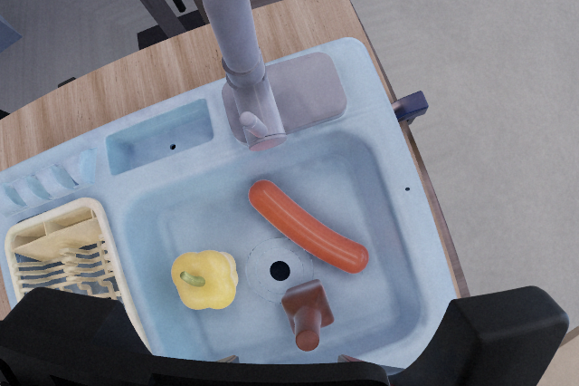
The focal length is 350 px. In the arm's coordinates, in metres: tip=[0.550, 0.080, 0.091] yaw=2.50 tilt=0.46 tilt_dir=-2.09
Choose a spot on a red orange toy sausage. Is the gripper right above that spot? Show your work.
Red orange toy sausage: at (333, 245)
Where the gripper would land: (296, 309)
Gap right in the picture ≈ 0.029 m
Gap up in the picture ≈ 0.045 m
Picture right, in the arm's axes = (cos(yaw), sin(yaw)) = (cos(2.50), sin(2.50)) = (-0.801, 0.598)
Picture up, in the arm's axes = (-sin(yaw), cos(yaw)) = (-0.598, -0.801)
Move = gap right × picture right + gap up × picture up = 0.029 × (-0.801, 0.598) + 0.045 × (-0.598, -0.801) = (-0.050, -0.019) m
New position = tip + move = (0.550, 0.080) + (-0.050, -0.019) = (0.500, 0.061) m
Length of the move = √((-0.050)² + (-0.019)²) = 0.053 m
Lined up (within 0.02 m)? 0.053 ≥ 0.02, so no
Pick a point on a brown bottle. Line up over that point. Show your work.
Brown bottle: at (303, 313)
Where the gripper would land: (296, 309)
Gap right in the picture ≈ 0.006 m
Gap up in the picture ≈ 0.002 m
Picture right, in the arm's axes = (cos(yaw), sin(yaw)) = (cos(2.50), sin(2.50)) = (-0.801, 0.598)
Picture up, in the arm's axes = (-sin(yaw), cos(yaw)) = (-0.598, -0.801)
Move = gap right × picture right + gap up × picture up = 0.006 × (-0.801, 0.598) + 0.002 × (-0.598, -0.801) = (-0.006, 0.002) m
New position = tip + move = (0.550, 0.080) + (-0.006, 0.002) = (0.544, 0.082) m
Length of the move = √((-0.006)² + 0.002²) = 0.006 m
Lined up before the move (within 0.02 m)? 0.006 < 0.02, so yes
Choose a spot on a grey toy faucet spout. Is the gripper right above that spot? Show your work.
Grey toy faucet spout: at (242, 50)
Where the gripper would land: (296, 309)
Gap right in the picture ≈ -0.023 m
Gap up in the picture ≈ 0.150 m
Picture right, in the arm's axes = (cos(yaw), sin(yaw)) = (cos(2.50), sin(2.50)) = (-0.801, 0.598)
Picture up, in the arm's axes = (-sin(yaw), cos(yaw)) = (-0.598, -0.801)
Move = gap right × picture right + gap up × picture up = -0.023 × (-0.801, 0.598) + 0.150 × (-0.598, -0.801) = (-0.071, -0.134) m
New position = tip + move = (0.550, 0.080) + (-0.071, -0.134) = (0.479, -0.054) m
Length of the move = √((-0.071)² + (-0.134)²) = 0.152 m
Lined up (within 0.02 m)? 0.152 ≥ 0.02, so no
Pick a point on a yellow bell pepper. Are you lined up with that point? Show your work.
Yellow bell pepper: at (210, 284)
Where the gripper would land: (296, 309)
Gap right in the picture ≈ -0.063 m
Gap up in the picture ≈ 0.016 m
Picture right, in the arm's axes = (cos(yaw), sin(yaw)) = (cos(2.50), sin(2.50)) = (-0.801, 0.598)
Picture up, in the arm's axes = (-sin(yaw), cos(yaw)) = (-0.598, -0.801)
Move = gap right × picture right + gap up × picture up = -0.063 × (-0.801, 0.598) + 0.016 × (-0.598, -0.801) = (0.041, -0.050) m
New position = tip + move = (0.550, 0.080) + (0.041, -0.050) = (0.591, 0.030) m
Length of the move = √(0.041² + (-0.050)²) = 0.065 m
Lined up (within 0.02 m)? 0.065 ≥ 0.02, so no
